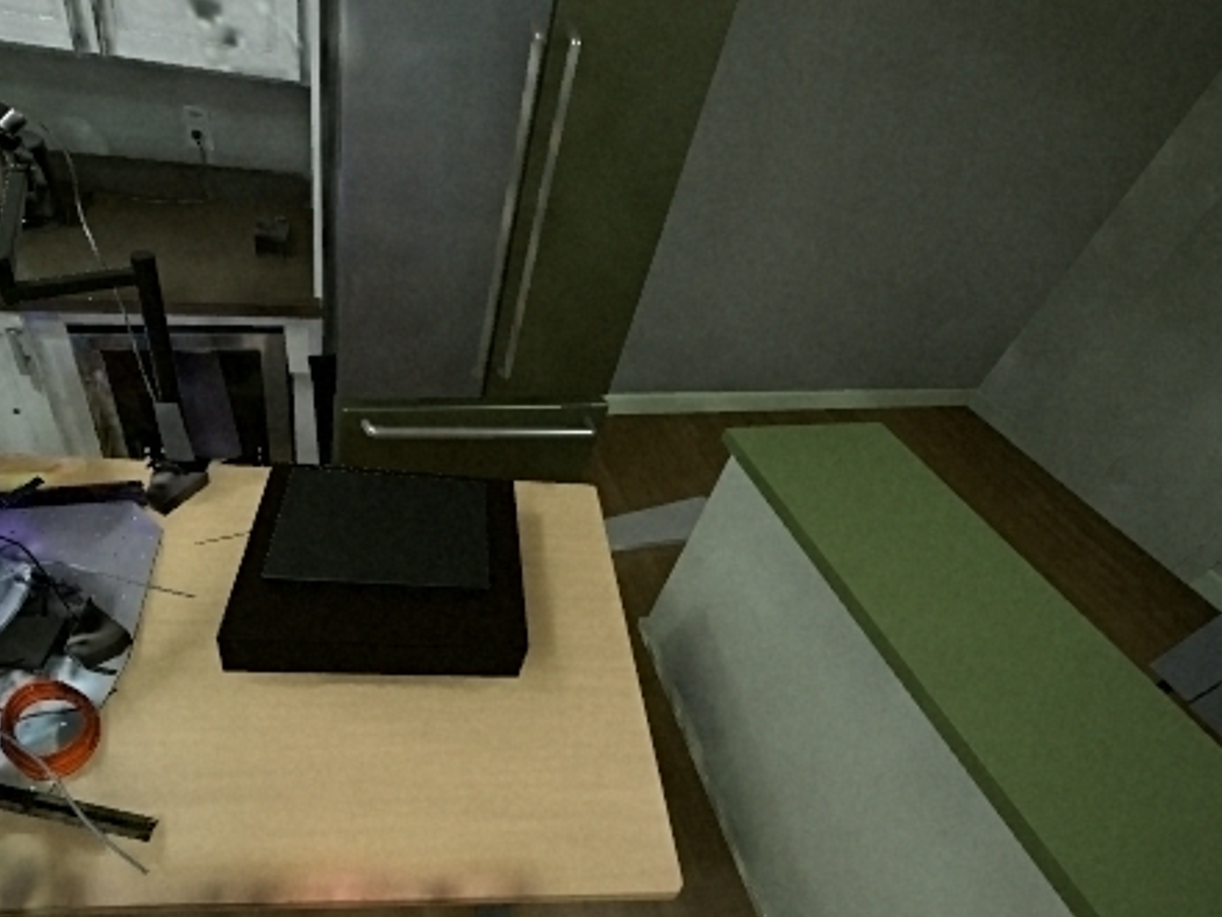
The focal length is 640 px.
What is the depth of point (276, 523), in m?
1.049
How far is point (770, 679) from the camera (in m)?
1.534
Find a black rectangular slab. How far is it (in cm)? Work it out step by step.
Location: (365, 521)
Edges: (275, 525), (485, 535)
Size in pixels = sqrt((485 - 275)^2 + (535 - 525)^2) = 210 px
True size ≈ 34.0 cm
Distance from the camera = focal length * true size / size in pixels = 640 * 34.0 / 210 = 103.6 cm
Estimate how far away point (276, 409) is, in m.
1.855
